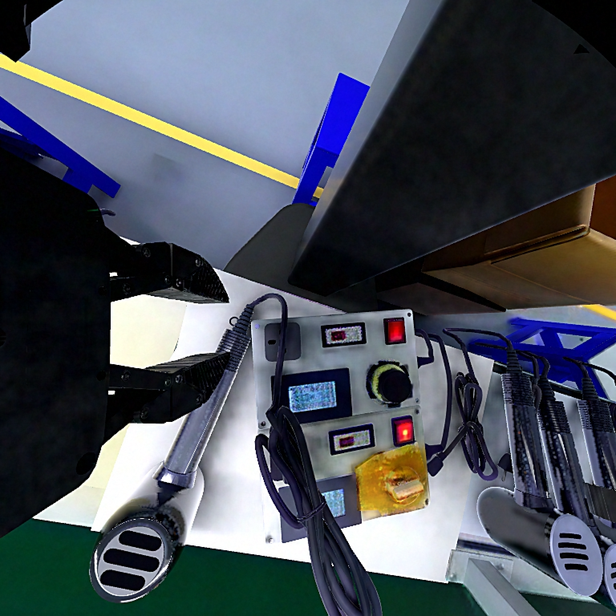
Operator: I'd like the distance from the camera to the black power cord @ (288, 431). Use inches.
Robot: approx. 8 in
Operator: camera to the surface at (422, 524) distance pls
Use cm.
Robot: approx. 34 cm
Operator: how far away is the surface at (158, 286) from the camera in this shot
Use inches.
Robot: approx. 4 in
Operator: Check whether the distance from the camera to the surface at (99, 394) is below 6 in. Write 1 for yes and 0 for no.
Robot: 1
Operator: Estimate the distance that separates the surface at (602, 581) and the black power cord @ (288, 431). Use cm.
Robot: approx. 41 cm
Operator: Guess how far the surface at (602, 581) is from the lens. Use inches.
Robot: approx. 11 in
